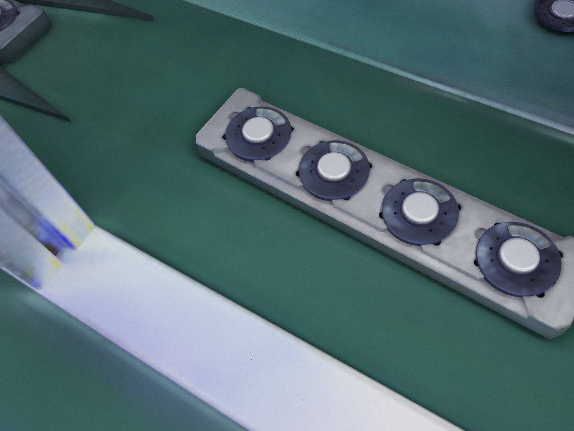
Checking the spot at (429, 390) against the spot at (109, 144), the one with less depth is the spot at (429, 390).
The range from the camera to the spot at (328, 392) is 23.5 cm.
The spot at (503, 383) lies at roughly 23.2 cm from the camera.
Seen from the camera, the spot at (304, 42) lies further off than the spot at (309, 396) by about 11.6 cm.
Seen from the camera, the spot at (85, 46) lies at a depth of 37.0 cm.
